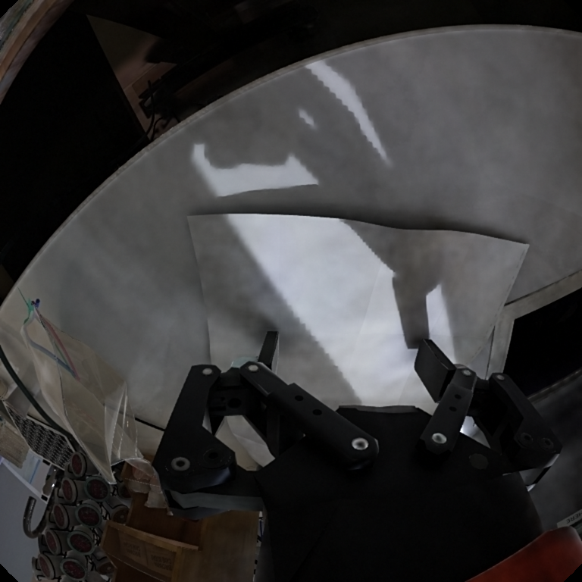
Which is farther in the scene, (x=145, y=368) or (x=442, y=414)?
(x=145, y=368)

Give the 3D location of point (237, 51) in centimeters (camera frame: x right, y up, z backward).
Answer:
(-15.7, 70.5, -58.4)

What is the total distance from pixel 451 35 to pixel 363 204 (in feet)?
0.286

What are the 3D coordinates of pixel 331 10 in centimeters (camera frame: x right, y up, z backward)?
(13.1, 90.4, -55.0)

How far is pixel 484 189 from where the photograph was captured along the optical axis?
0.322 feet

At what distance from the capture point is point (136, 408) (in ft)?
0.778

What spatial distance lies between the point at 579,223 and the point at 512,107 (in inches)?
3.53

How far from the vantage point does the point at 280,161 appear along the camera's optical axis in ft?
0.332

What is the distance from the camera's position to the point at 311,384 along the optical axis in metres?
0.180

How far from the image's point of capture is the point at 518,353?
0.326 m

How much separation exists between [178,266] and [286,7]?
86.1 cm

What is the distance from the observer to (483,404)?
0.335ft

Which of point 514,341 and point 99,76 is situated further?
point 99,76

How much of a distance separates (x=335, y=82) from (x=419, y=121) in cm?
3.6

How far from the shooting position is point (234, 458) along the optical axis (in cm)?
6.5

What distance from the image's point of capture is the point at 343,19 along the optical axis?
566 millimetres
